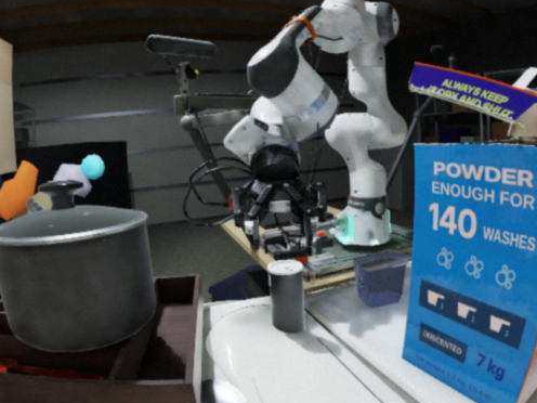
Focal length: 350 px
Along the viewing direction, how far away is the small dark spice jar? Answer in inches. Leave out the unit.
Answer:
16.0
Measure the width of the small dark spice jar from the image. Answer in inches. Leave out the unit.
Answer:
1.6
Need to know the nearer one: the translucent blue container located at 385,271 or the blue laundry powder box located at 513,265.
Answer:
blue laundry powder box
